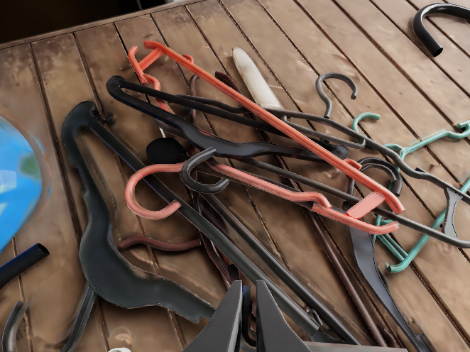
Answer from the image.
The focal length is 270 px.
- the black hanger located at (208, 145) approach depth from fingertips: 157 mm
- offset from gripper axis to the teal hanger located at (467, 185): 210 mm to the right and 23 mm down
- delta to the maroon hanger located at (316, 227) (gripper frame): 57 mm to the right, 45 mm down and 119 mm forward
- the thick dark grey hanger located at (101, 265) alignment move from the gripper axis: 118 mm to the left and 56 mm down
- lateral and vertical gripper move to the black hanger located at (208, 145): 37 mm to the left and 18 mm up
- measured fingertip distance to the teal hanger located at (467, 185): 262 mm
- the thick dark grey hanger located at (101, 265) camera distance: 211 mm
